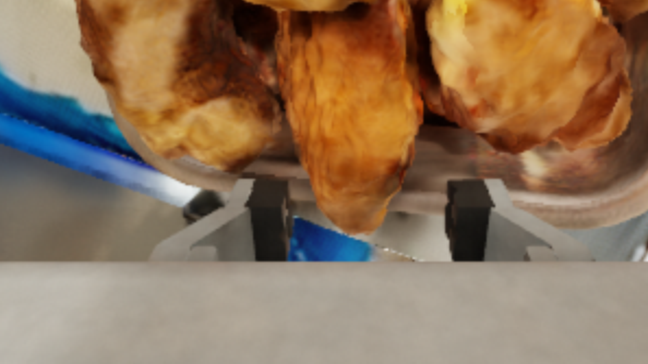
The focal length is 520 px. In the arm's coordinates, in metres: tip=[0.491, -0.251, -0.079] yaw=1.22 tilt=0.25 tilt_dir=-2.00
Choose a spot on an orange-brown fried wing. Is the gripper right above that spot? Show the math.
Orange-brown fried wing: at (358, 136)
Spot straight below the gripper: (380, 173)
Gap right in the image ≈ -0.006 m
Gap up in the image ≈ 0.013 m
Image right, in the arm's axes = (cos(yaw), sin(yaw)) = (cos(1.22), sin(1.22)) = (0.344, 0.939)
Image up, in the arm's axes = (-sin(yaw), cos(yaw)) = (-0.939, 0.344)
Move = gap right * image right + gap up * image up = -0.006 * (0.344, 0.939) + 0.013 * (-0.939, 0.344) = (-0.014, -0.001) m
Goal = tip + move = (0.491, -0.251) + (-0.014, -0.001) = (0.477, -0.252) m
Distance to move = sqrt((-0.014)^2 + (-0.001)^2) = 0.014 m
Lined up (within 0.02 m)? 0.014 < 0.02, so yes
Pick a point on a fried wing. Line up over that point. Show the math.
Fried wing: at (145, 44)
Spot straight below the gripper: (380, 173)
Gap right in the image ≈ -0.066 m
Gap up in the image ≈ 0.041 m
Image right, in the arm's axes = (cos(yaw), sin(yaw)) = (cos(1.22), sin(1.22)) = (0.344, 0.939)
Image up, in the arm's axes = (-sin(yaw), cos(yaw)) = (-0.939, 0.344)
Move = gap right * image right + gap up * image up = -0.066 * (0.344, 0.939) + 0.041 * (-0.939, 0.344) = (-0.061, -0.048) m
Goal = tip + move = (0.491, -0.251) + (-0.061, -0.048) = (0.430, -0.299) m
Distance to move = sqrt((-0.061)^2 + (-0.048)^2) = 0.078 m
Lined up before the move (within 0.02 m)? 0.078 >= 0.02, so no
